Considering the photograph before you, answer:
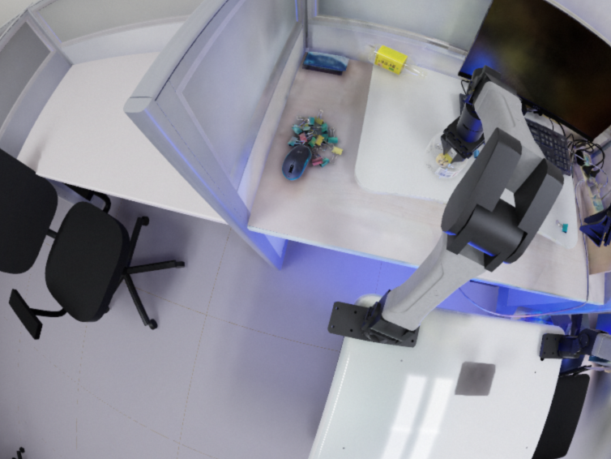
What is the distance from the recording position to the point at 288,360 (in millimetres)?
1257

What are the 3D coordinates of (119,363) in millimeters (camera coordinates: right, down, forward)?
(-1081, 781, 1248)

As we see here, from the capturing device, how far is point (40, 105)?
836 mm

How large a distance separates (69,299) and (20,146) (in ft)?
2.557

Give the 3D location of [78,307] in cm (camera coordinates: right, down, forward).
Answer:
(-95.3, 32.9, 87.1)

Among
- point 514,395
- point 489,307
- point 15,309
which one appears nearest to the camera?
point 514,395

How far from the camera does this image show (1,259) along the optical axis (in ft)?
2.169

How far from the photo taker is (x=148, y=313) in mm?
1329

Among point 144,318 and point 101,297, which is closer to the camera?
point 101,297

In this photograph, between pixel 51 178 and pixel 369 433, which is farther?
pixel 51 178

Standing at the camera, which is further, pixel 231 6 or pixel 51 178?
pixel 51 178

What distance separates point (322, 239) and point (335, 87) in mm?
461

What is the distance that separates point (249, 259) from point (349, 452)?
3.435 feet

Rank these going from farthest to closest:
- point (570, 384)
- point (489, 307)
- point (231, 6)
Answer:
point (489, 307)
point (570, 384)
point (231, 6)

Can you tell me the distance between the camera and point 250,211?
66.4cm

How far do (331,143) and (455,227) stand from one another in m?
0.511

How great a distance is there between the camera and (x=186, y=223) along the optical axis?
1461 mm

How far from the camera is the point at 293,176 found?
0.665m

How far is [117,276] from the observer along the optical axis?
941mm

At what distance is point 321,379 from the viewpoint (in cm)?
122.7

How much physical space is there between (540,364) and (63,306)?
1750mm

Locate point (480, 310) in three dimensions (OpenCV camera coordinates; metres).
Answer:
(0.952, 0.440, 1.279)

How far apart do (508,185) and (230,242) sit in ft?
4.367
